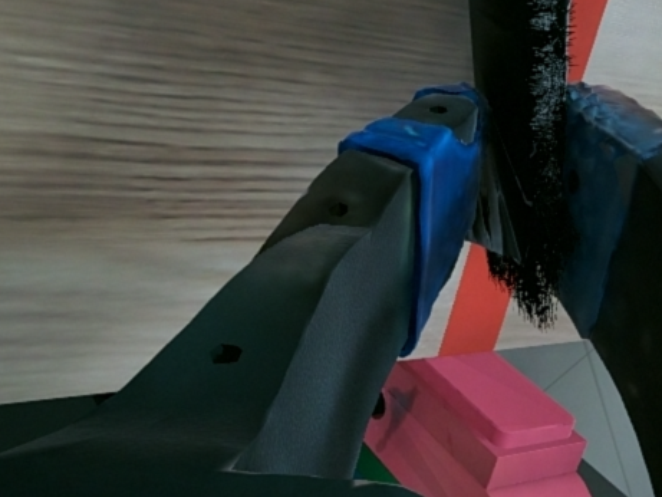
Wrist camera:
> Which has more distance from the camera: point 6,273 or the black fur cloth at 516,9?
point 6,273
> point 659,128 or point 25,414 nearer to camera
point 659,128
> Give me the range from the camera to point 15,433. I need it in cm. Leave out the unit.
43.2
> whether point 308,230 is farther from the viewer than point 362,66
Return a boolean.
False
